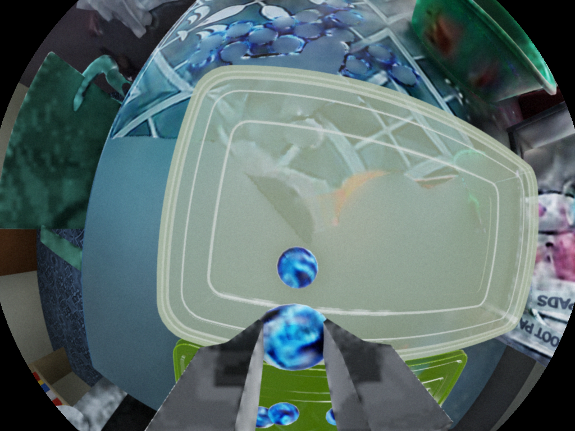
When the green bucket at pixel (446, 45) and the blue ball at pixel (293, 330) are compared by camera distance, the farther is the green bucket.
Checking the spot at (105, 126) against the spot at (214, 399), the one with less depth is the spot at (214, 399).
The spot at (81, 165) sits 464 millimeters from the camera.
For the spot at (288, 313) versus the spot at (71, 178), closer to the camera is the spot at (288, 313).
